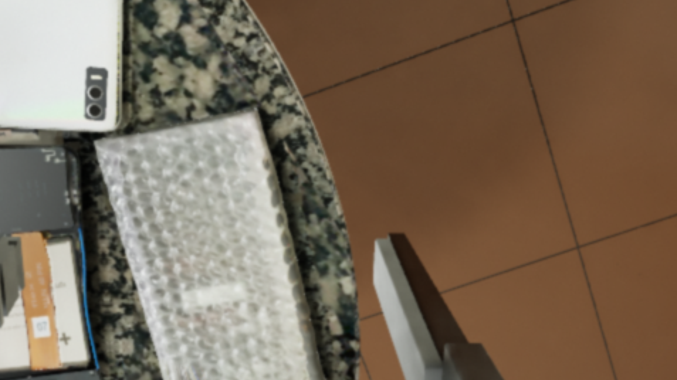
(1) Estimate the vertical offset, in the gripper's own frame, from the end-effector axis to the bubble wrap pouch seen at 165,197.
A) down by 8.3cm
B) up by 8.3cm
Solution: A
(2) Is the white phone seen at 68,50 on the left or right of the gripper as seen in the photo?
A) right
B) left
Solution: B
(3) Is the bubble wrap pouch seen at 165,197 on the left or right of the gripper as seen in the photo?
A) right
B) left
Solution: B
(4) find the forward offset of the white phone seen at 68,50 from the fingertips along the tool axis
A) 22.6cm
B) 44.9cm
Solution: A
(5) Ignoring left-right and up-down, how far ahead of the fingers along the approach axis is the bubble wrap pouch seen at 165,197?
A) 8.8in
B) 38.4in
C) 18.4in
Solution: A
